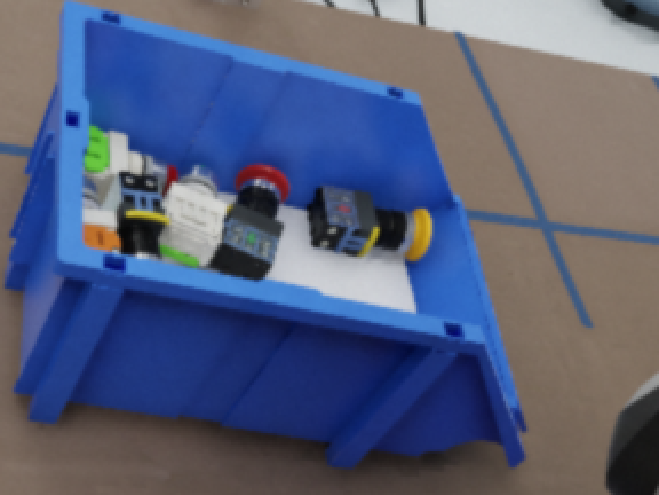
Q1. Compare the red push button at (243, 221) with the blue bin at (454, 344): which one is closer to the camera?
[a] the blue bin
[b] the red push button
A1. a

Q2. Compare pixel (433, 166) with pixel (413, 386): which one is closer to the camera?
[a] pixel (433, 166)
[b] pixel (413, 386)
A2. b

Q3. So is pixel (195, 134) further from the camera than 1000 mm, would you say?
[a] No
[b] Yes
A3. a

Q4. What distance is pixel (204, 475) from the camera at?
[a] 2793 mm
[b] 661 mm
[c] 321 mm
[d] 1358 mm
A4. b

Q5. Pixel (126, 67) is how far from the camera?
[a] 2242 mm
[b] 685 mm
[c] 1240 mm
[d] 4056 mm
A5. b

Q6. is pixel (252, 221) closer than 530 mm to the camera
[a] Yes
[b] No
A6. b

